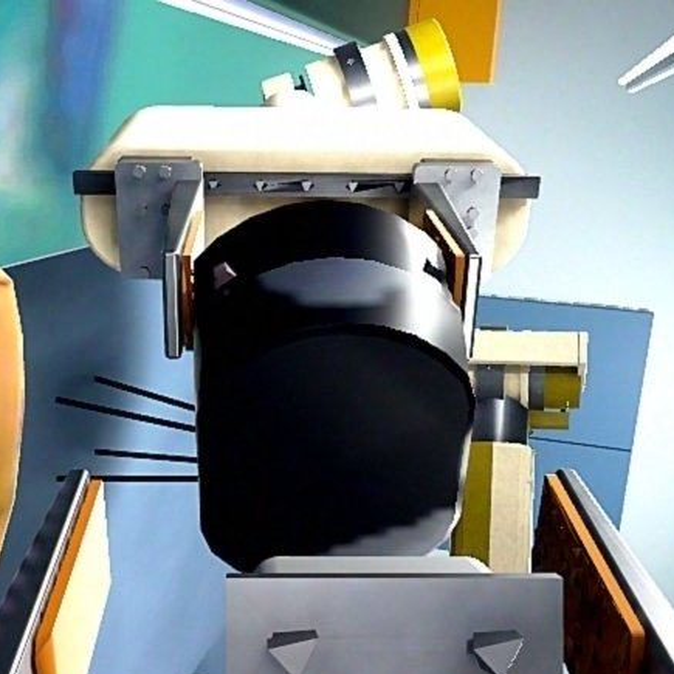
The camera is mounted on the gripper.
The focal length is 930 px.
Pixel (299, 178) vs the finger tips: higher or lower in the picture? Higher
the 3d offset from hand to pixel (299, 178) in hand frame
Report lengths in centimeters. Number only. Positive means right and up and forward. (-0.1, 4.0, 14.1)
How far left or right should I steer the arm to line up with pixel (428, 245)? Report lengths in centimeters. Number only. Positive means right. 2.8
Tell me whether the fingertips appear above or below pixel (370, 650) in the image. Above
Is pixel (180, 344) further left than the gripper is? Yes
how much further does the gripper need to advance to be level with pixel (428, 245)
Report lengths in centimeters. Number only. 6.1
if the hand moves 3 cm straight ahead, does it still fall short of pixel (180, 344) Yes
